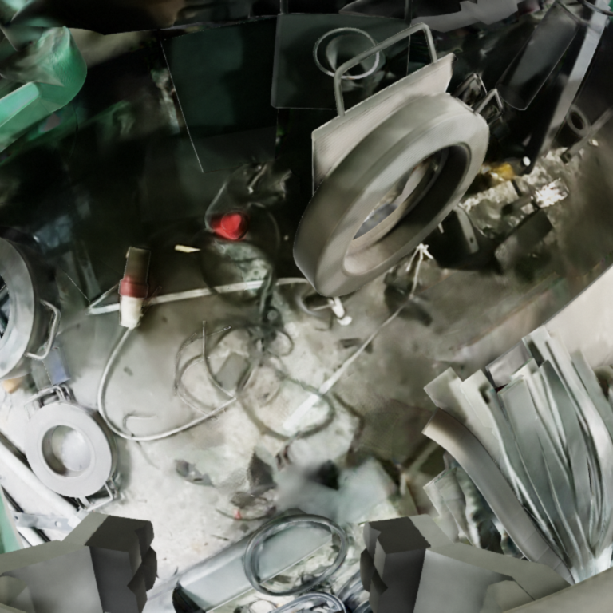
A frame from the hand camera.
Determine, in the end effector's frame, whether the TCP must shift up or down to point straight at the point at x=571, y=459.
down
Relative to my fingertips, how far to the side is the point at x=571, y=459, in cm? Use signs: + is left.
-28.4
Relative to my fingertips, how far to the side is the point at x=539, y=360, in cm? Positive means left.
-26.2
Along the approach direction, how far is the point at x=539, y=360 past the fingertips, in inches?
8.9
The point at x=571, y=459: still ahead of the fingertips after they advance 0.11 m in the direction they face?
yep
